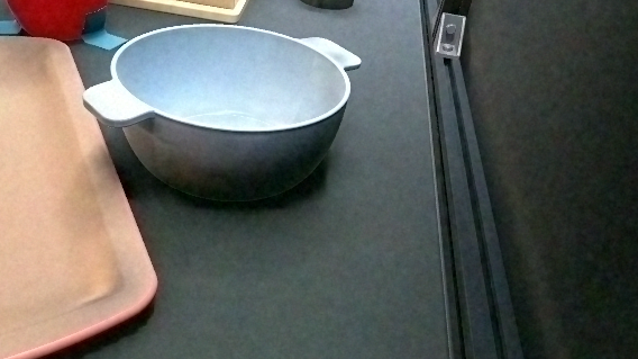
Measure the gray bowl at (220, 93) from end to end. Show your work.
Actual span ≈ 11.9 cm
Edge pixels: (84, 92), (337, 129)
Apparent span = √((337 - 84)² + (129 - 92)²) = 256 px
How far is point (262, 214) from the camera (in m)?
0.297
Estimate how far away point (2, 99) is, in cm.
34.5
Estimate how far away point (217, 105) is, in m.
0.369
